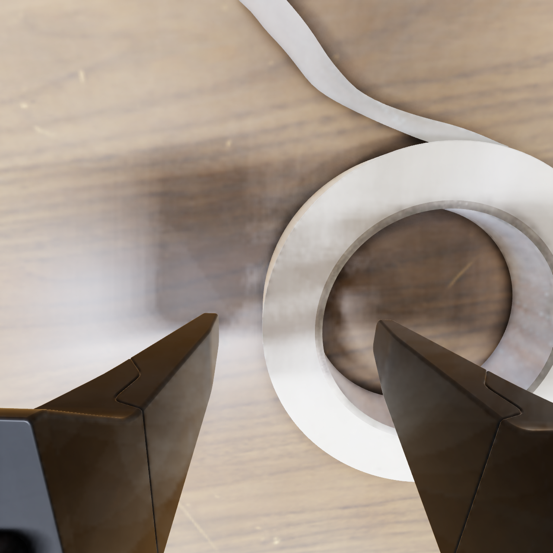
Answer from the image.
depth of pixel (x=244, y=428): 16 centimeters.
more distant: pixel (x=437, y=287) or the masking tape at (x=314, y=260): Pixel (x=437, y=287).
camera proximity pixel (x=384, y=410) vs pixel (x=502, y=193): Pixel (x=502, y=193).
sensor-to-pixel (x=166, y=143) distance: 13 centimeters.
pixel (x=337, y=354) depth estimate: 15 centimeters.
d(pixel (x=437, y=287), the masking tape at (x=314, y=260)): 6 centimeters.
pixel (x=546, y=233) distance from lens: 12 centimeters.
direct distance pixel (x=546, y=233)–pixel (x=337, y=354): 8 centimeters.
